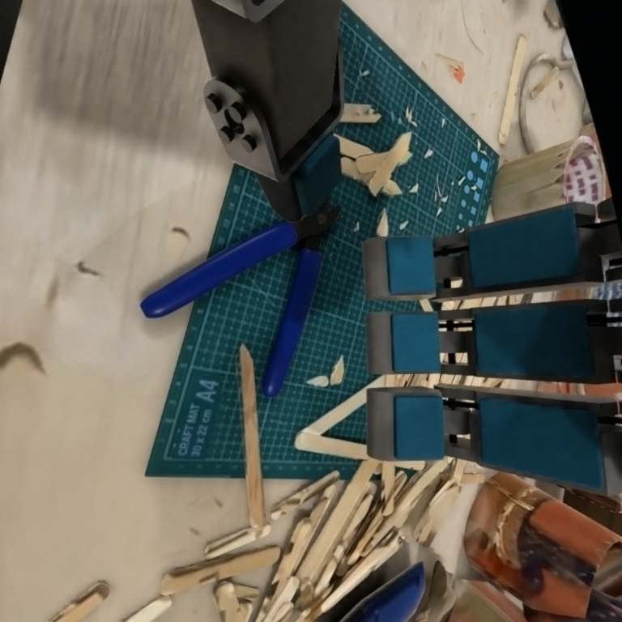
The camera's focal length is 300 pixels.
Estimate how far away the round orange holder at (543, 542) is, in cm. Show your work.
Physical span ≈ 9.3 cm
Edges: (518, 599), (570, 507)
Apparent span = √((570 − 518)² + (599 − 507)²) = 106 px
Distance from the camera = focal length × physical span ÷ apparent span = 300 × 9.3 ÷ 106 = 26.3 cm
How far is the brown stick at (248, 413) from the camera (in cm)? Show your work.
Physical span ≈ 11.5 cm
Edges: (242, 342), (258, 526)
Apparent span = √((258 − 242)² + (526 − 342)²) = 185 px
Distance from the camera = focal length × physical span ÷ apparent span = 300 × 11.5 ÷ 185 = 18.6 cm
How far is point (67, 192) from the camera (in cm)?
13.5
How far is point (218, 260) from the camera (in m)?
0.158
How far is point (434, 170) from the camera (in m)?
0.245
